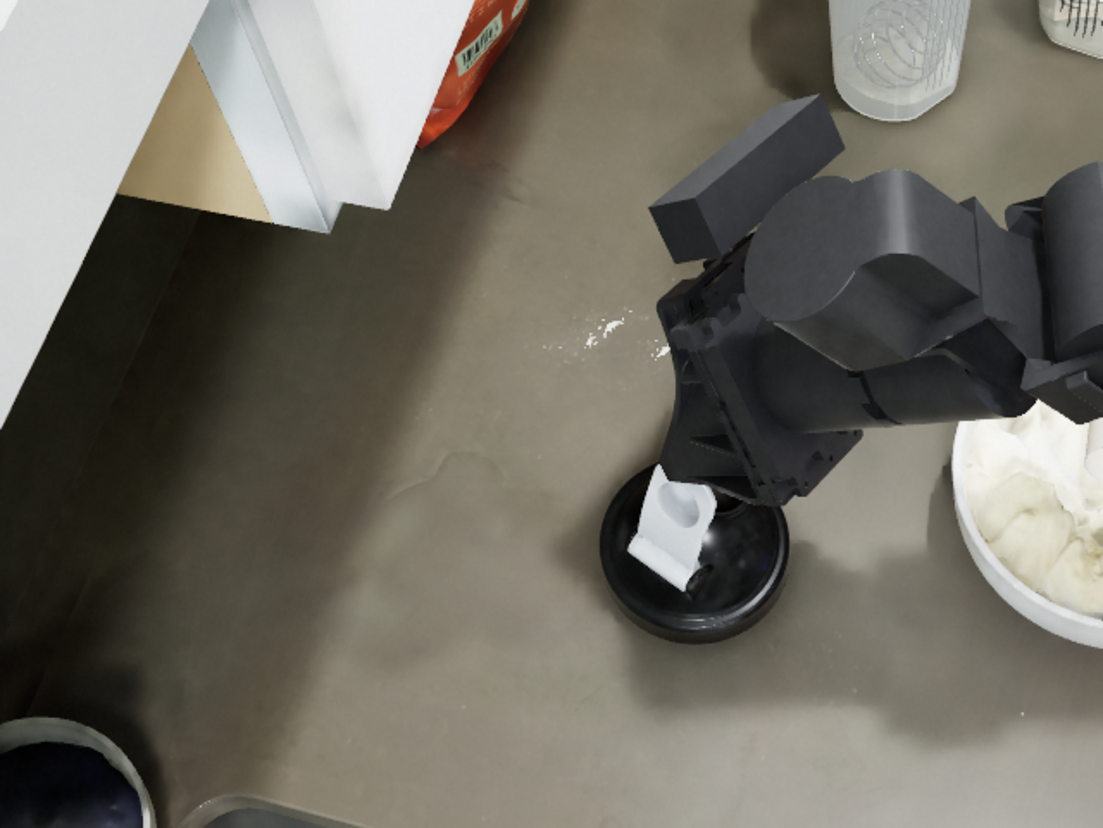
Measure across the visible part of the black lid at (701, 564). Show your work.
Real size ≈ 9.5 cm
Opposite edges: (601, 529), (780, 593)
Size in pixels = √((780 − 601)² + (593 − 529)²) = 190 px
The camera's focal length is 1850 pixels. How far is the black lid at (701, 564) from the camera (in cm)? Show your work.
Depth = focal length × real size / size in pixels = 1850 × 9.5 / 190 = 92.5 cm
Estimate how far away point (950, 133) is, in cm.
105.2
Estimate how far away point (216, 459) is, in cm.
101.3
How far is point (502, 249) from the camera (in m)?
1.05
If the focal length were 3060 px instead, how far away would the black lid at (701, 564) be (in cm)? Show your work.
Depth = focal length × real size / size in pixels = 3060 × 9.5 / 190 = 153.0 cm
